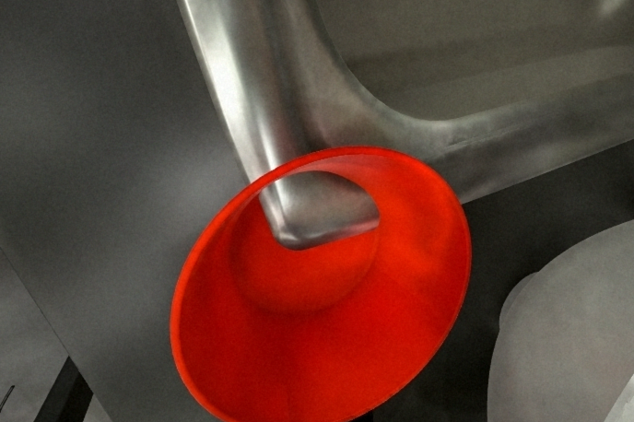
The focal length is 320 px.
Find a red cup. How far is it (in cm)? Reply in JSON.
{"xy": [283, 325], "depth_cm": 11.0}
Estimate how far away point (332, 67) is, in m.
0.099
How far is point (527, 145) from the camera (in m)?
0.140
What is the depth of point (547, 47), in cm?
29.4
